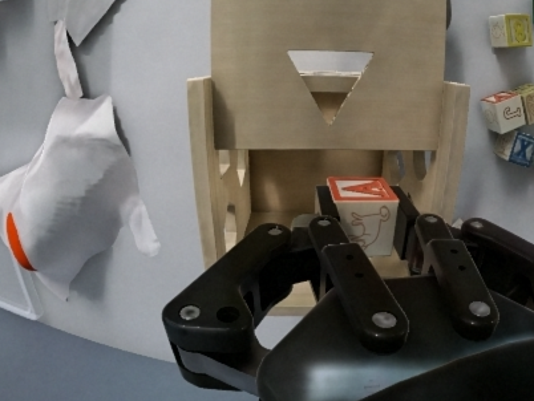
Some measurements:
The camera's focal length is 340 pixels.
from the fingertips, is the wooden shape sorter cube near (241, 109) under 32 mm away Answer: No
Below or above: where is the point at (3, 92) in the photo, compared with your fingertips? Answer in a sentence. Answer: In the photo, the point at (3, 92) is above the fingertips.
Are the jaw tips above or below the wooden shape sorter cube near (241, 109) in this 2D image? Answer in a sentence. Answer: In the 2D image, the jaw tips are below the wooden shape sorter cube near (241, 109).
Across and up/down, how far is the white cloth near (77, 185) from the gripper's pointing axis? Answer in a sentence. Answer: It's 243 mm to the left and 32 mm down.
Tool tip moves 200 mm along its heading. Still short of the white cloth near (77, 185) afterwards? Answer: No
